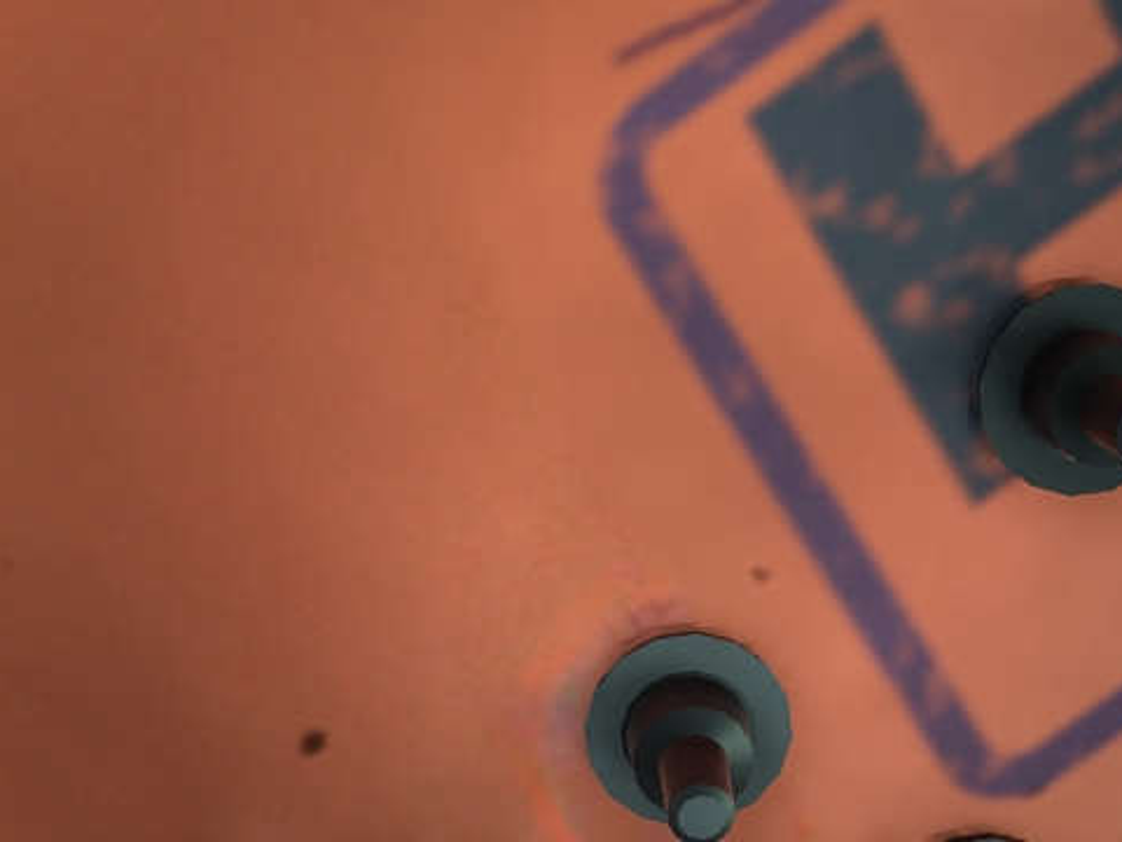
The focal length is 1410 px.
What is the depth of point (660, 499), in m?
0.094
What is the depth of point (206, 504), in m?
0.092
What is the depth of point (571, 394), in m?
0.092
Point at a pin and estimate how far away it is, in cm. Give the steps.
Location: (650, 737)
Edge pixels: (624, 806), (751, 652)
Span in pixels = sqrt((751 - 624)**2 + (806 - 652)**2) = 200 px
Real span ~ 1.4 cm
Distance from the camera = focal length * real span / span in pixels = 1410 * 1.4 / 200 = 9.9 cm
